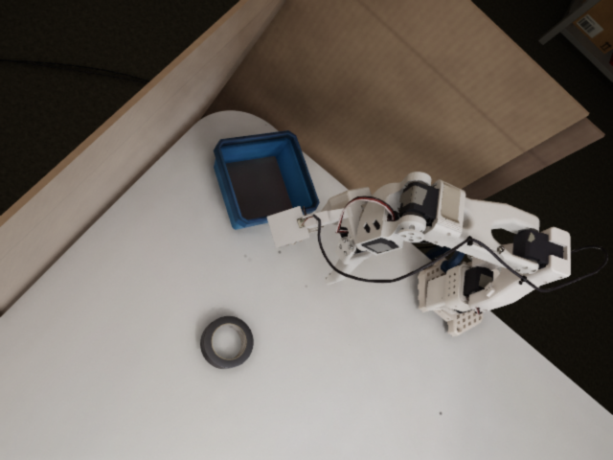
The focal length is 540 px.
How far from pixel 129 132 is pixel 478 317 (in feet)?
1.847

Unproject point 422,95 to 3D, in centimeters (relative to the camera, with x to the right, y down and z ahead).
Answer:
(12.8, -14.8, 59.1)

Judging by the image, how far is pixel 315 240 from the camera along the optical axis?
2.391 feet

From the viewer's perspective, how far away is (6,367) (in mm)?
539

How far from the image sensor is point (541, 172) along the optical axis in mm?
2087

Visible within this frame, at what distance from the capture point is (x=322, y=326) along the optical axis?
27.29 inches

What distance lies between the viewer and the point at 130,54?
153.2 centimetres

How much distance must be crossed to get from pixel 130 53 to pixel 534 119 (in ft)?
4.248

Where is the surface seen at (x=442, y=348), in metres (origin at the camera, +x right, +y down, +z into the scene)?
(0.193, 0.167, 0.757)

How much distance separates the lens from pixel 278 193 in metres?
0.724

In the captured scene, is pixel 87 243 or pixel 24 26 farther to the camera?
pixel 24 26

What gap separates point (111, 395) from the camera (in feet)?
1.870

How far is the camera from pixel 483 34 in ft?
1.646

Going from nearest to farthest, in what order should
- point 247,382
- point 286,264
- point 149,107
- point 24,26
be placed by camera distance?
point 149,107 < point 247,382 < point 286,264 < point 24,26

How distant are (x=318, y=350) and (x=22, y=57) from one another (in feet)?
3.965

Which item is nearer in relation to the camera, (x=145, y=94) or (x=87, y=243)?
(x=145, y=94)

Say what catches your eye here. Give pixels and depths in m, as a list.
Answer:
- black tape roll [207,339]: 0.610 m
- blue box [259,186]: 0.716 m

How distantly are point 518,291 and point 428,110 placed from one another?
222 mm
